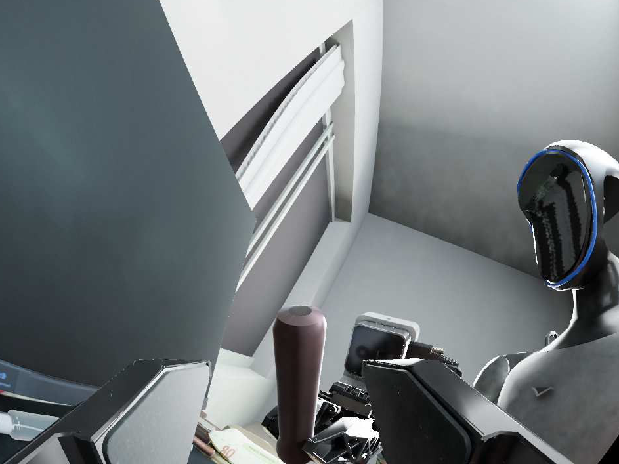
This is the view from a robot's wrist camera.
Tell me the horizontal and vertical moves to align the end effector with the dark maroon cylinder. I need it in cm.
right: 0.4cm, up: 0.8cm
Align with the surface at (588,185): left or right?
right
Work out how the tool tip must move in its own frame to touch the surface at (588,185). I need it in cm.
right: 24.4cm, up: 7.1cm, forward: 4.9cm
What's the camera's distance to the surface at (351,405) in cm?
approximately 14.6cm
